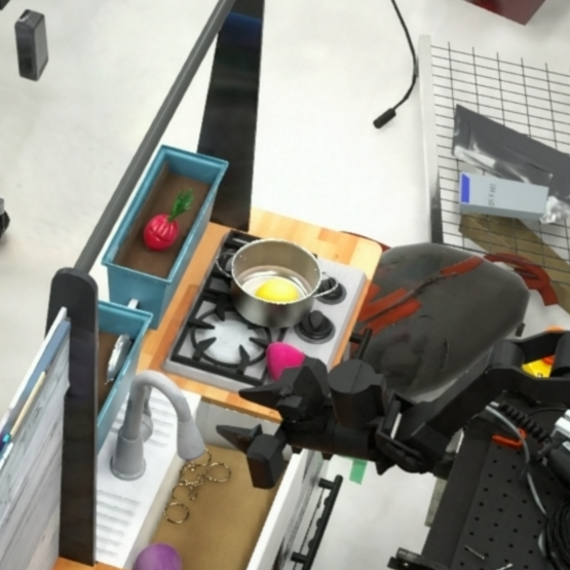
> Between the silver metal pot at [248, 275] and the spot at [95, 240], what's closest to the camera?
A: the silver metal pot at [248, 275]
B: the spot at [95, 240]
B
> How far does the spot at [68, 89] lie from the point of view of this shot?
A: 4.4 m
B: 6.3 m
A
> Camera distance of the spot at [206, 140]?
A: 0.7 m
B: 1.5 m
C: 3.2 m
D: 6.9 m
C
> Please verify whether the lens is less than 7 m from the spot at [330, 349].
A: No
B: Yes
B
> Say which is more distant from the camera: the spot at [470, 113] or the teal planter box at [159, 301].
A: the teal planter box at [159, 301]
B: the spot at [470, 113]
B
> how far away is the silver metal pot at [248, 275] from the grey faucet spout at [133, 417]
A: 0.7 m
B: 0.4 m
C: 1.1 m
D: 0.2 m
B
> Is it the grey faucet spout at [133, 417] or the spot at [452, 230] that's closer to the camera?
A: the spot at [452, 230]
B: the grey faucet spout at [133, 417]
B
